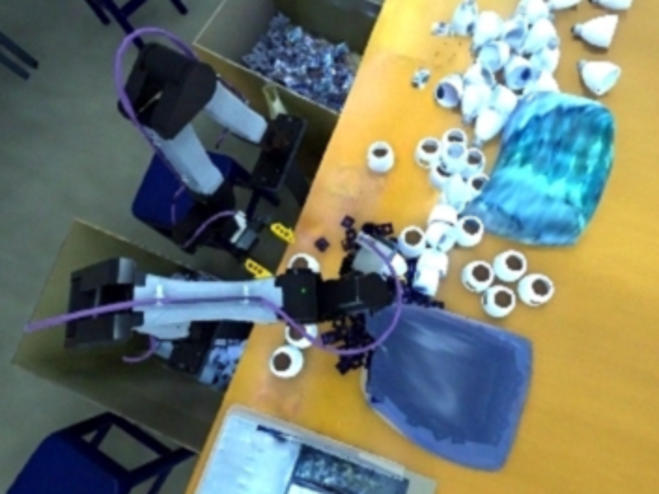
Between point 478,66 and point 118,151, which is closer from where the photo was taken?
point 478,66

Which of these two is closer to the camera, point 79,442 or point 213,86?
point 213,86

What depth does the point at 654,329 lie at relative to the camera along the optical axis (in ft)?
2.357

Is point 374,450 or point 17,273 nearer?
point 374,450

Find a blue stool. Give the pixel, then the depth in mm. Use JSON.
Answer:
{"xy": [86, 480], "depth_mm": 1120}

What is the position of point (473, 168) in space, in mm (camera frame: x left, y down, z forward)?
(-342, -183, 834)

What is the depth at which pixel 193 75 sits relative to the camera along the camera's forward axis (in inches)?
22.26

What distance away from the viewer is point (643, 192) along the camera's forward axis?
793 mm

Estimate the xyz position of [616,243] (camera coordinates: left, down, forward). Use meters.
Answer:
(-0.663, -0.008, 0.775)

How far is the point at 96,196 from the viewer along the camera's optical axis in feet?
6.204

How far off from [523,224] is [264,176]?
2.028ft

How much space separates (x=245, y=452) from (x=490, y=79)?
101.5 centimetres

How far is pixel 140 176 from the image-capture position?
1.883m

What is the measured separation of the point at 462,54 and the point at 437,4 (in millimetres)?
182

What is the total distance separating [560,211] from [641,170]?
30.4 cm

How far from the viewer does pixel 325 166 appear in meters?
0.942

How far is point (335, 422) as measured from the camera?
0.784 m

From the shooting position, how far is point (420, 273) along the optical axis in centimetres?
77.1
